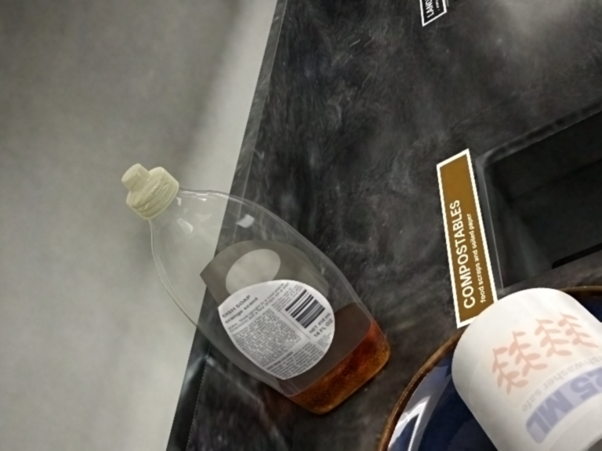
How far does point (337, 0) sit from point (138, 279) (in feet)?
2.37

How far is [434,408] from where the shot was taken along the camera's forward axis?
1.448 feet

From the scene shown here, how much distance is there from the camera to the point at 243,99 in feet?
2.38

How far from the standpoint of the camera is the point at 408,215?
61.0 centimetres

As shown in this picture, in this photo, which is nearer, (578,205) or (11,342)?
(11,342)

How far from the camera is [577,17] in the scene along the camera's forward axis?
645 millimetres

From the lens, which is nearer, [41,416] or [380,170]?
[41,416]

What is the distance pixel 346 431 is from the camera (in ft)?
1.62

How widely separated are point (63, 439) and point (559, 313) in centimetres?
26.9

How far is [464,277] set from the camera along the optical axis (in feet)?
1.70

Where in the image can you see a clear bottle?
(290,343)

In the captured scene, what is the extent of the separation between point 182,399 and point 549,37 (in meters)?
0.46

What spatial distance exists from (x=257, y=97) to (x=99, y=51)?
213mm

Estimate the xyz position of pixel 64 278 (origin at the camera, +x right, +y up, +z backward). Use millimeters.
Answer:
(-145, -32, -433)

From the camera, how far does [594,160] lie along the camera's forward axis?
59.5cm

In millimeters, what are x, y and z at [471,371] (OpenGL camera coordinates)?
(86, -74, -356)

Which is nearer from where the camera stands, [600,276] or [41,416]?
[41,416]

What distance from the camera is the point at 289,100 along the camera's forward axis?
2.535 feet
